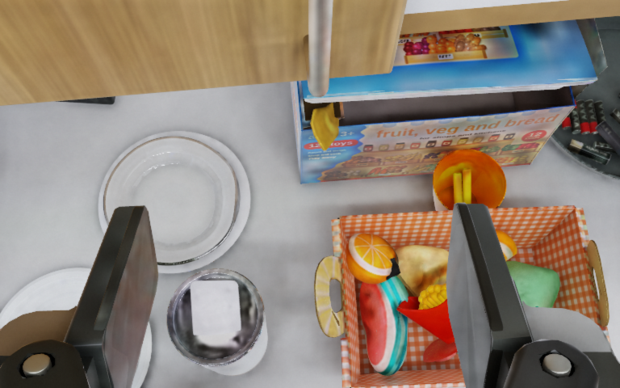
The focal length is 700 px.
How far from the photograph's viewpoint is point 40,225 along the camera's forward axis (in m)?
0.826

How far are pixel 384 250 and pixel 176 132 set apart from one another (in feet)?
0.980

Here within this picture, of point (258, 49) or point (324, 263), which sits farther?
point (324, 263)

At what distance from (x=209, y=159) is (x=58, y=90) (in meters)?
0.515

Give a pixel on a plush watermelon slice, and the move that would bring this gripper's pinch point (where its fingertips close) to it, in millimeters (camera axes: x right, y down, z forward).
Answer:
(391,352), offset (86, 156, 569)

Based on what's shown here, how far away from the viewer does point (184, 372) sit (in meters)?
0.769

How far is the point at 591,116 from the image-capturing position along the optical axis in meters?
0.857

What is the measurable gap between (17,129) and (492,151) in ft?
1.896

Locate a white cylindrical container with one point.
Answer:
(260,344)

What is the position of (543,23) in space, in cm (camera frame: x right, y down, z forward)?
(22.9, -16.6, 68.3)

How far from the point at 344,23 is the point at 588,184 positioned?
2.109 feet

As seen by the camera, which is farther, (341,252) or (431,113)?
(431,113)

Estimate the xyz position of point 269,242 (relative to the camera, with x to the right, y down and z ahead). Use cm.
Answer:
(-4.8, 5.6, 81.9)

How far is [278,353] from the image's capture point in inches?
30.53

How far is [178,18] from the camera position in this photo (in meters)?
0.275

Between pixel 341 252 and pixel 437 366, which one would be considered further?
pixel 437 366

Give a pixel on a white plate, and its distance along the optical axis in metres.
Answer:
(224,151), 0.842 metres

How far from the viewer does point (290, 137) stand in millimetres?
863

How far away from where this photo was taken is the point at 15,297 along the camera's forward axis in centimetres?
78.3

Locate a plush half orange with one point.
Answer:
(375, 253)

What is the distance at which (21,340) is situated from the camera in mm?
112
